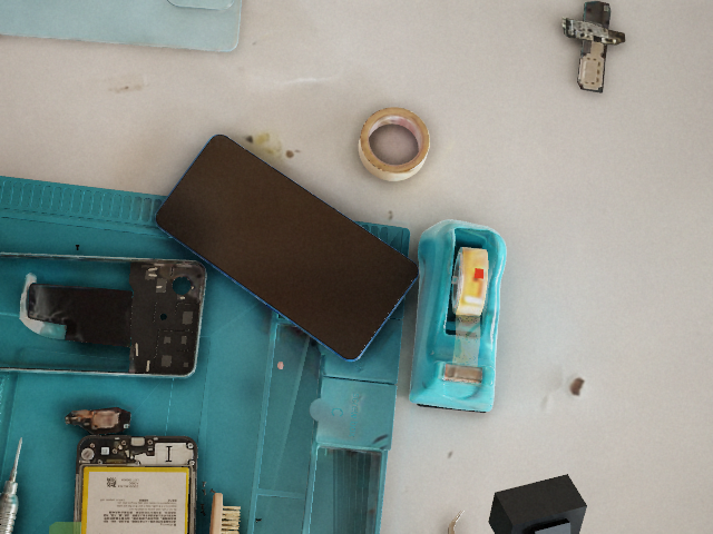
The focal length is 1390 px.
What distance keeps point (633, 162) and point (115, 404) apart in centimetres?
38.1

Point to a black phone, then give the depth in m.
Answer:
(273, 225), 0.893 m

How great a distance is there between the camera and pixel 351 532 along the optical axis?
0.865m

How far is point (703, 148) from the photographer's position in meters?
0.947

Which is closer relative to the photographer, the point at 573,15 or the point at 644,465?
the point at 644,465

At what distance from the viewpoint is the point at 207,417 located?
0.876 meters

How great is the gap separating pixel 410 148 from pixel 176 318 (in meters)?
0.194

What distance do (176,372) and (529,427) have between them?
0.751ft

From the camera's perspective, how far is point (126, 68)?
3.051ft

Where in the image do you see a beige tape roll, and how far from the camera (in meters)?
[382, 117], 0.915 meters

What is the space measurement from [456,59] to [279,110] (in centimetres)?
12.7

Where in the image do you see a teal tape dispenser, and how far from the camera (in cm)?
(440, 369), 84.0 cm

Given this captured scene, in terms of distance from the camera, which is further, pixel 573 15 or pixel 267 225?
pixel 573 15

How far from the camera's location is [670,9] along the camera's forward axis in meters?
0.970

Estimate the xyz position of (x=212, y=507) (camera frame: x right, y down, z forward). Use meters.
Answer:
(-0.089, 0.149, 0.857)

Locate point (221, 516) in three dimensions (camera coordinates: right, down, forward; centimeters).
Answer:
(-8.3, 15.3, 85.0)

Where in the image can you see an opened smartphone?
(130, 454)

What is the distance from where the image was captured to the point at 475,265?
2.760ft

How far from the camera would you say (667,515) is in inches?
34.83

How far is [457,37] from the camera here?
3.126 ft
